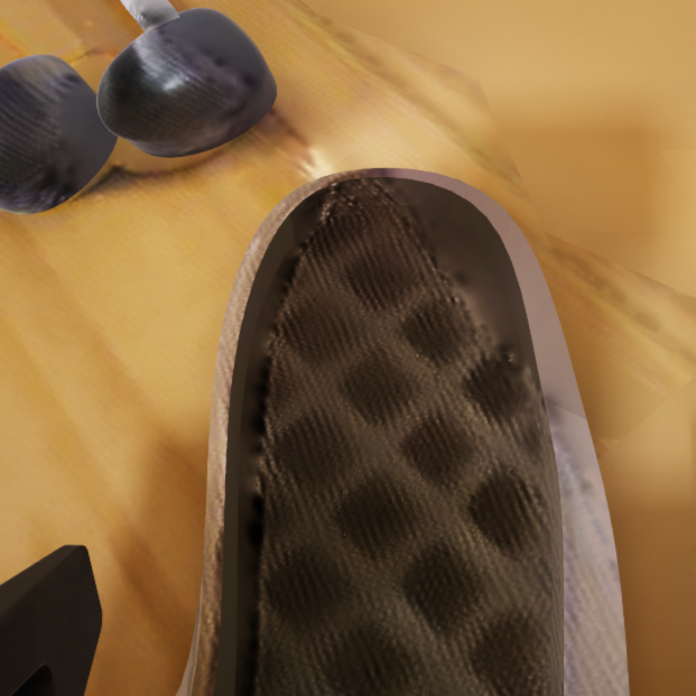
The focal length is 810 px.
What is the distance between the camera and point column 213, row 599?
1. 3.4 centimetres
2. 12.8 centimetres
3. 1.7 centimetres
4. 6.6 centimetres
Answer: 2.
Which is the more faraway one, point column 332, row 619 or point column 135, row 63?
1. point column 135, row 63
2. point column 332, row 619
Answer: 1.
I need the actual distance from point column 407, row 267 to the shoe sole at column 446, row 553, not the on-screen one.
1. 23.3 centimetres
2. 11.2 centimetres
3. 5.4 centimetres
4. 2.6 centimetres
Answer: 3.
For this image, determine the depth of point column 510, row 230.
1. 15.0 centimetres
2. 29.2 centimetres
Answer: 1.
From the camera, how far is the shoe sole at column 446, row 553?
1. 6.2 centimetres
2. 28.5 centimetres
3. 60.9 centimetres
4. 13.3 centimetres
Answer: 4.
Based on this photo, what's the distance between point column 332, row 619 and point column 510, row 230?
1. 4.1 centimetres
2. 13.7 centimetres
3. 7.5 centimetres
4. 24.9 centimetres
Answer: 3.
